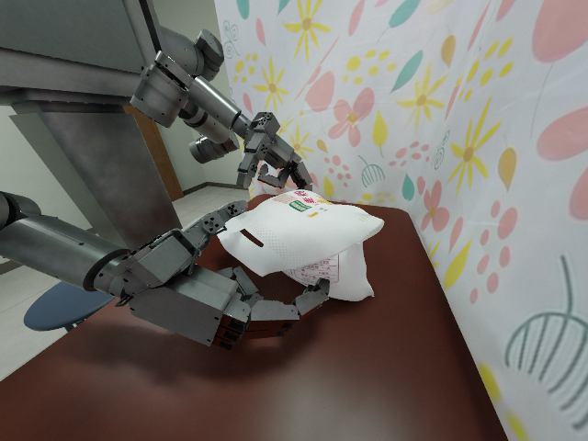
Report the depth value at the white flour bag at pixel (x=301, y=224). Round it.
24 cm

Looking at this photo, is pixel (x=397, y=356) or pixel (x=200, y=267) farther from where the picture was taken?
pixel (x=397, y=356)

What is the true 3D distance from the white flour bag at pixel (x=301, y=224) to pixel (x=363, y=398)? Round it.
22 cm

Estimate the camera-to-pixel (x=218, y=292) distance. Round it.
17 cm

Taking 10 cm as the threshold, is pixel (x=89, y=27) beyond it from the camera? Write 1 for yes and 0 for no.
1

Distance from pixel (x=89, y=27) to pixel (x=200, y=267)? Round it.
47 cm

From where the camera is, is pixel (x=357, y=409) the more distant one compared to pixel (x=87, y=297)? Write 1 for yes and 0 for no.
0

